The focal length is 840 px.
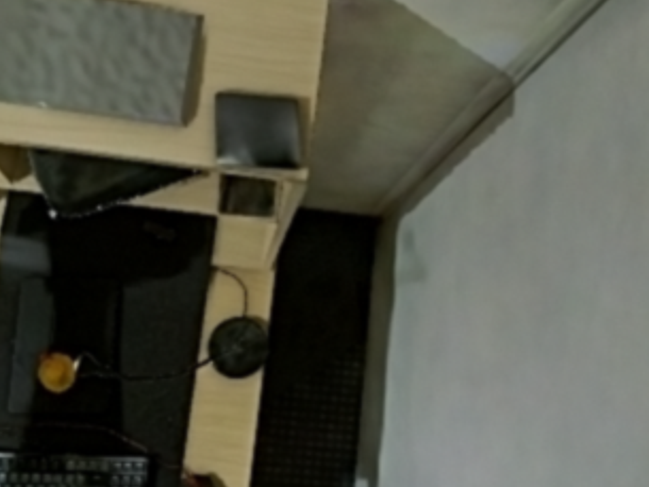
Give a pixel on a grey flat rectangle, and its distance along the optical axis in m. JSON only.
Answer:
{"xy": [77, 32], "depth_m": 0.990}

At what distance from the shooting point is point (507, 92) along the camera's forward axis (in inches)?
55.36

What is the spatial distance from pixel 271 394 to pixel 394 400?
0.532 meters

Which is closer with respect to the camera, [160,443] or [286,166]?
[286,166]

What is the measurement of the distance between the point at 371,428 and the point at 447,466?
78.0cm

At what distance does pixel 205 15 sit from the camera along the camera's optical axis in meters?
1.026

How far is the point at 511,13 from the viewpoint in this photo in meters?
1.153

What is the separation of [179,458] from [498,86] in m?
0.921

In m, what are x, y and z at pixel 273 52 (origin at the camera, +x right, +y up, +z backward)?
(-0.062, 0.237, -1.029)

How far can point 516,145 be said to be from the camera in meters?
1.338

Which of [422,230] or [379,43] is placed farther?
[422,230]

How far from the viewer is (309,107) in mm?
1023

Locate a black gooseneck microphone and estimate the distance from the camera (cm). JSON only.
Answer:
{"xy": [243, 360], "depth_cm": 169.8}

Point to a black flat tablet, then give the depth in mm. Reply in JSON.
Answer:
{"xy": [52, 326], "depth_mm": 1668}

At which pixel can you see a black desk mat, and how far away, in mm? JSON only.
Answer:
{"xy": [43, 247], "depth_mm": 1687}

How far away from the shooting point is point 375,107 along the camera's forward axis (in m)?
1.587

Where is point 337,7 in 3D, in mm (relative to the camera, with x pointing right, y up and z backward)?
(19, 343, -1195)

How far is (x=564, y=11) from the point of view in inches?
44.42

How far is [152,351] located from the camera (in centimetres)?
169.6

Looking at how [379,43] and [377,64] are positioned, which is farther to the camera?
[377,64]

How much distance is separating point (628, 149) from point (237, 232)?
0.954m
